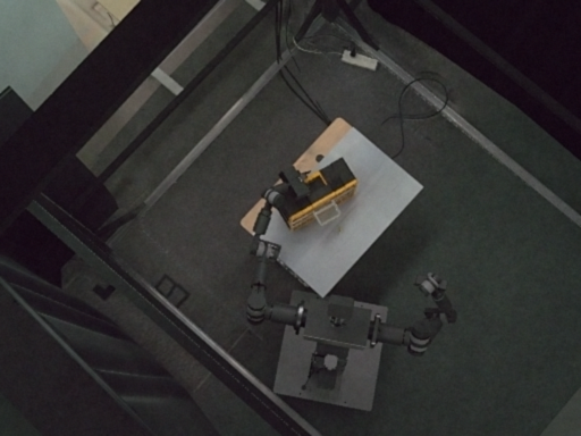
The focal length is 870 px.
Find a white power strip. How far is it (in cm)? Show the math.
Location: (355, 59)
Edges: (343, 53), (376, 64)
Span in the image = sqrt((376 - 343)^2 + (64 - 53)^2) = 35 px
True span ≈ 21.7 cm
Distance = focal length * true span / span in the image = 870 * 21.7 / 35 = 539.4 cm
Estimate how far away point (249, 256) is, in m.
5.231
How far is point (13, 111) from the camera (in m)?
3.417
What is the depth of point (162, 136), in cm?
539.9
